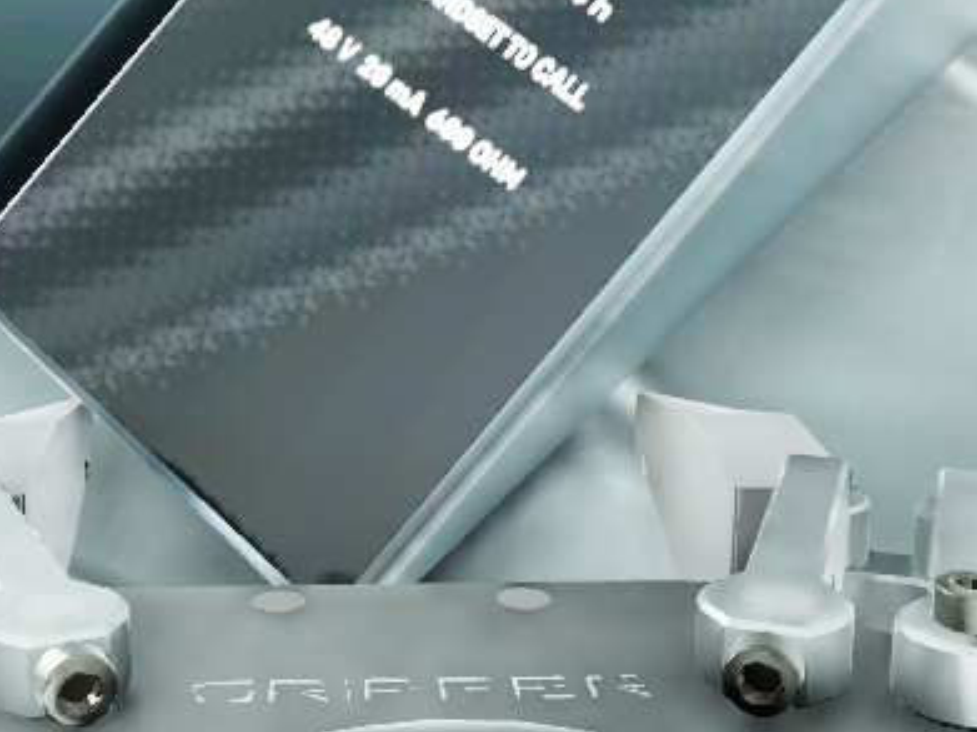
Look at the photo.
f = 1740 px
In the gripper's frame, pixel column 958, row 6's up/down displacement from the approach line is 2in up.
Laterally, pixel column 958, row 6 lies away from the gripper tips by 4in to the right.
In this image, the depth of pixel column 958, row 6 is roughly 10in.
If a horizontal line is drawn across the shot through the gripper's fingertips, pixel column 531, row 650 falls below it.
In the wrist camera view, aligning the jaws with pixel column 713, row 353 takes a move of 2in to the right and 0in up.
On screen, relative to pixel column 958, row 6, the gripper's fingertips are lower.
